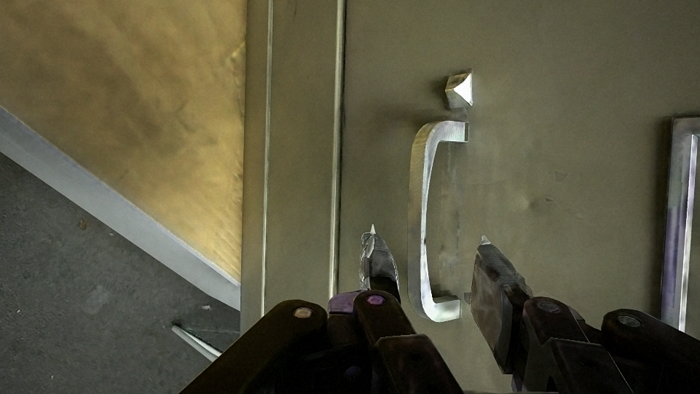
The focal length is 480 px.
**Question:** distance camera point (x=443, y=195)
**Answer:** 9.7 inches

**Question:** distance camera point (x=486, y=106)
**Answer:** 8.9 inches

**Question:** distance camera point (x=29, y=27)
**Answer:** 12.0 inches

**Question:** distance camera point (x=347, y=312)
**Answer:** 5.0 inches

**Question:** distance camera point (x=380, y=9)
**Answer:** 11.0 inches

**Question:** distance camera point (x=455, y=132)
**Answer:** 8.9 inches

